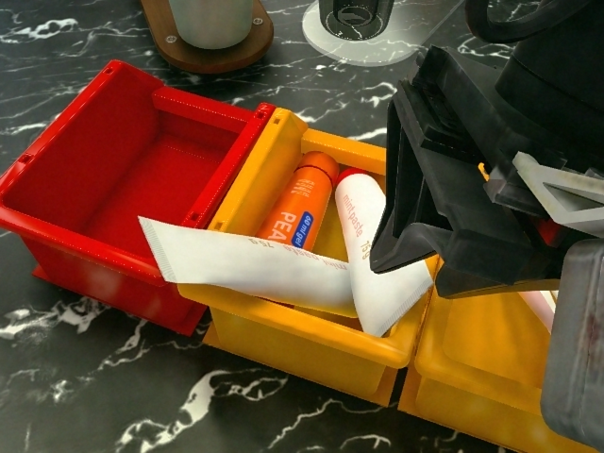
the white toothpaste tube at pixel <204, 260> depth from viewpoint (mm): 266
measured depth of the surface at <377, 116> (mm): 483
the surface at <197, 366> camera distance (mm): 351
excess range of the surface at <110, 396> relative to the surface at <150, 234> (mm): 68
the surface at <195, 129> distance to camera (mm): 450
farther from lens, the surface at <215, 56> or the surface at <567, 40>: surface at <215, 56>
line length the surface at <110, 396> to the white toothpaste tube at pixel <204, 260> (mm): 128
